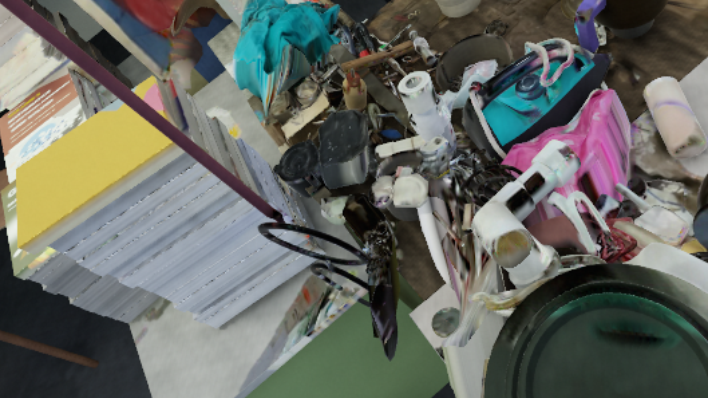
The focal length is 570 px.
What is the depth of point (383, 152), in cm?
91.9
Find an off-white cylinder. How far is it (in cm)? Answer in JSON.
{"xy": [693, 140], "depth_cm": 76.8}
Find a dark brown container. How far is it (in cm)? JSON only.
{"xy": [632, 18], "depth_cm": 85.5}
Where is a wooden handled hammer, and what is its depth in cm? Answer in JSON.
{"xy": [355, 64], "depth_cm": 105.6}
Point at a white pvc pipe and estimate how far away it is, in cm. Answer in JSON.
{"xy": [565, 162], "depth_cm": 71.9}
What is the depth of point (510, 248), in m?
0.628
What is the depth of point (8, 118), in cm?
121.1
